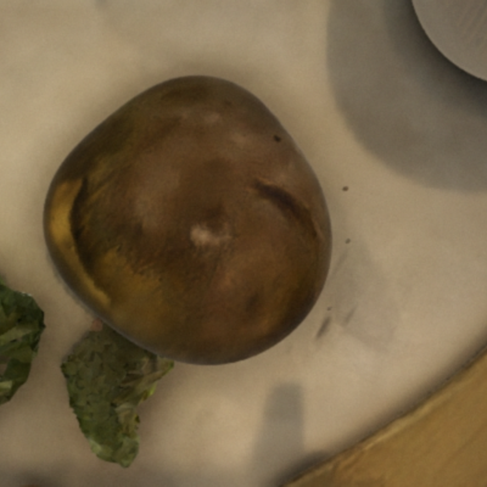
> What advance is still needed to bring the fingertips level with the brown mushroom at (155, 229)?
5.3 centimetres
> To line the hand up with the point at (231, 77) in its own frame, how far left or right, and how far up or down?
1.1 centimetres to the right; 1.7 centimetres up
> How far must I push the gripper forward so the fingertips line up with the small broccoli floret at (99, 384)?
5.8 centimetres
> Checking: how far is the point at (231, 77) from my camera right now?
18.2 centimetres
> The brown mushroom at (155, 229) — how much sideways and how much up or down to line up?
0.6 centimetres to the left; 0.4 centimetres up
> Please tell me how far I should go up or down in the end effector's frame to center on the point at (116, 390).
4.4 centimetres down
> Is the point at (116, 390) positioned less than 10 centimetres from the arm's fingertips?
yes
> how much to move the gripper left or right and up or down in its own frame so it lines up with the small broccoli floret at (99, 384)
2.0 centimetres to the left; 4.0 centimetres down
